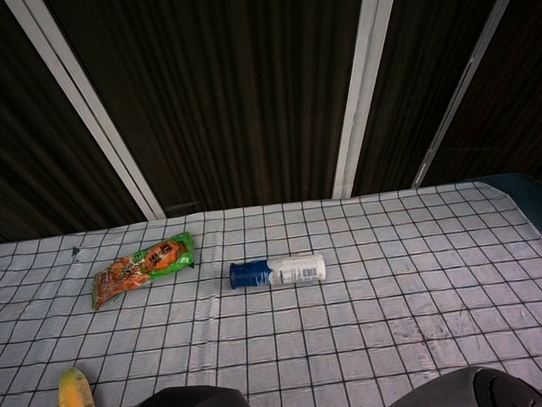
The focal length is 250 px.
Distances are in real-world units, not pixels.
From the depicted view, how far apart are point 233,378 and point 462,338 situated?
0.366 meters

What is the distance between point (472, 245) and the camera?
1.673 ft

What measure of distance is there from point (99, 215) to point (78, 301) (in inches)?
8.42

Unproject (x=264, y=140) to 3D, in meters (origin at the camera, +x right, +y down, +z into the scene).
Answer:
(-0.015, -0.142, 0.565)

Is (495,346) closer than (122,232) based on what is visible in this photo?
Yes

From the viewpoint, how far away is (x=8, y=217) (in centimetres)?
54.7

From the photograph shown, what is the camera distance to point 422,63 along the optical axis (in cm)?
57.0

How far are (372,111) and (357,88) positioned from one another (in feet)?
0.274

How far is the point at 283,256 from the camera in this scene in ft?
1.725

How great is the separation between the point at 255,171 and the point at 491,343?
0.538 metres

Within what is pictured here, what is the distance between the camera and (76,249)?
569 mm

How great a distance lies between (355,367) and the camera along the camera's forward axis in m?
0.383

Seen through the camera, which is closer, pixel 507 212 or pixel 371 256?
pixel 371 256

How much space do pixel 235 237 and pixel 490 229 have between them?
54.4 cm

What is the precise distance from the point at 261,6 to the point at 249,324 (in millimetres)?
521

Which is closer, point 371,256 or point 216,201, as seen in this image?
point 371,256

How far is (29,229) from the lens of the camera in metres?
0.584

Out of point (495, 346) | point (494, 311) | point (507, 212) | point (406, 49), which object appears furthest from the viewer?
point (507, 212)

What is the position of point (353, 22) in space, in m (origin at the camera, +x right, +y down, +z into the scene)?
(0.142, -0.310, 0.431)

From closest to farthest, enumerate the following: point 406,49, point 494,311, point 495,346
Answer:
point 495,346 → point 494,311 → point 406,49

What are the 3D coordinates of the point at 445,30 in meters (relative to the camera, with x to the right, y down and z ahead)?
(0.382, -0.379, 0.551)

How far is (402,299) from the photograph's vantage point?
0.447m

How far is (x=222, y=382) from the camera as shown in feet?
1.249
